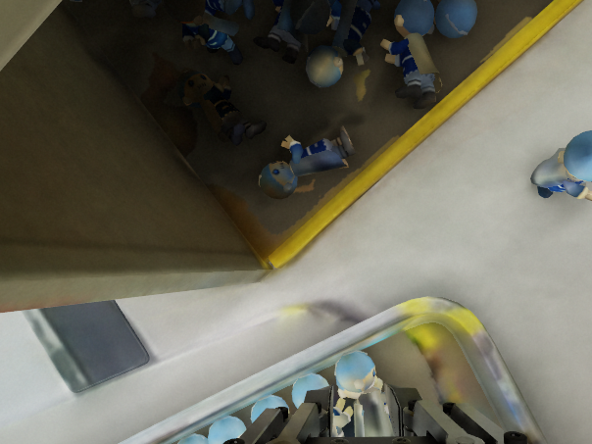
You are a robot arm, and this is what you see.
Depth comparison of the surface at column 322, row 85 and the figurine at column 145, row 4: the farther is the figurine at column 145, row 4.
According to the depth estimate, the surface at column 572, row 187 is twenty centimetres from the camera.
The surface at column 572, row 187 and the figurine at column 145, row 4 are thirty centimetres apart.
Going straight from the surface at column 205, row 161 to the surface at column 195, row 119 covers three centimetres.
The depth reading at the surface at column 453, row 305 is twenty-two centimetres.
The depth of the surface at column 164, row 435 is twenty-seven centimetres.
